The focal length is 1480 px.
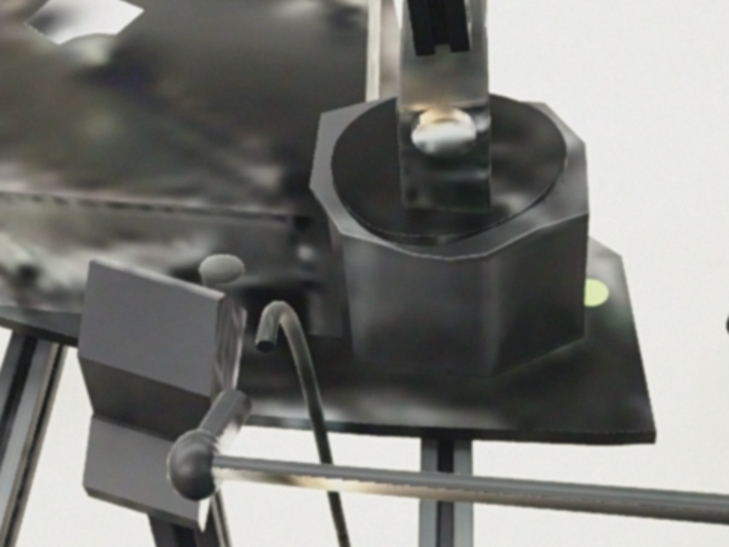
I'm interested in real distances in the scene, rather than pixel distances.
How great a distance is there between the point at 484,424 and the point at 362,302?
0.065 meters

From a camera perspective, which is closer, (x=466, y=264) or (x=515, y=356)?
(x=466, y=264)

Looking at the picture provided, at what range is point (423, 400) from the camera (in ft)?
1.864

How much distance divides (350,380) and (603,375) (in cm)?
9.8

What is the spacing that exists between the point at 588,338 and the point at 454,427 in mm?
70

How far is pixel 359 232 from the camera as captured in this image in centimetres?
54.2

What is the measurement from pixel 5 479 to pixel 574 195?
0.791 feet

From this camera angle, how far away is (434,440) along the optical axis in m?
0.564

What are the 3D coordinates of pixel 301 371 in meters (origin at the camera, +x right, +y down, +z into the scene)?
(-0.017, 0.026, 0.398)

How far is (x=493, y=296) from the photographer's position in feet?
1.786

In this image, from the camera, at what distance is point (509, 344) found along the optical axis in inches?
22.28

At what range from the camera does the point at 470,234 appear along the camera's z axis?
21.09 inches

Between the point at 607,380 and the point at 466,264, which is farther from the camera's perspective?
the point at 607,380

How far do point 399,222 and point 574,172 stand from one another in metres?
0.070

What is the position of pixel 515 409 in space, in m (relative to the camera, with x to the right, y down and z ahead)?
(0.057, 0.051, 0.562)

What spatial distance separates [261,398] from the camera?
57.4 centimetres

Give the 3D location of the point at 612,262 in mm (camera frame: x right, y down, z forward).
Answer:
(103, -4, 619)

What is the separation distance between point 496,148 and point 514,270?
5.3 centimetres

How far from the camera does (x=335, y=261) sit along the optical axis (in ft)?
1.857

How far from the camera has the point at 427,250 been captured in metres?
0.536
